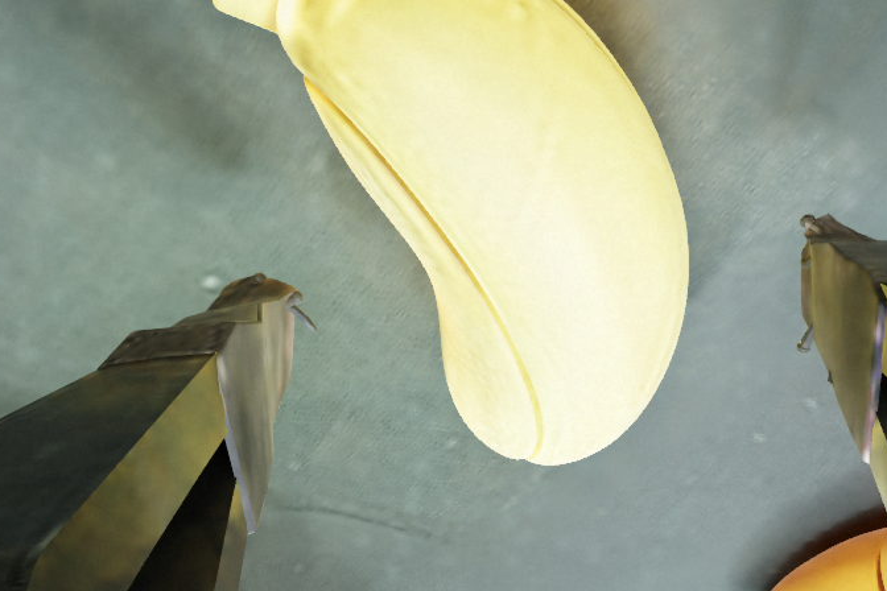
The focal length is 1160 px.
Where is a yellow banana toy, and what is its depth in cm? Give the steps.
Location: (540, 347)
Edges: (380, 207), (617, 64)
Apparent size = √((617 − 380)² + (207 − 64)²) = 277 px
Physical size ≈ 3.1 cm
Depth = focal length × physical size ÷ apparent size = 1160 × 3.1 ÷ 277 = 13.0 cm
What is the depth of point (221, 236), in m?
0.17
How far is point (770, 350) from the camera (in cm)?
19.2
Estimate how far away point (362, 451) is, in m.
0.21
